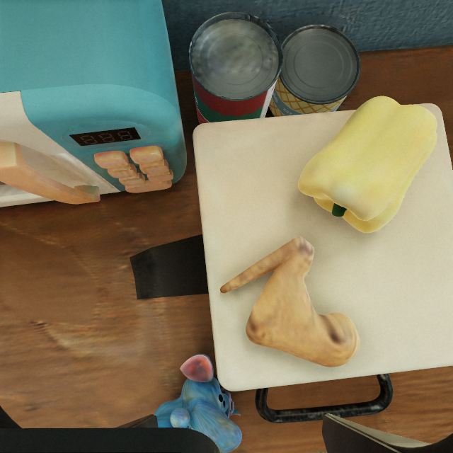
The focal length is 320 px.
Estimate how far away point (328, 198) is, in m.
0.160
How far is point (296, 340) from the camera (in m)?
0.151
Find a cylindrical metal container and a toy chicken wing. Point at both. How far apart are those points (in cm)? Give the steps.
Cylindrical metal container: at (249, 59), depth ~ 21.5 cm
Toy chicken wing: at (316, 333), depth ~ 15.0 cm
Difference in the image plane ~ 16.6 cm
Depth difference = 21.5 - 15.0 = 6.5 cm
Total distance = sqrt(difference in the image plane**2 + depth difference**2) = sqrt(16.6**2 + 6.5**2) = 17.8 cm
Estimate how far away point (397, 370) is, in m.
0.170
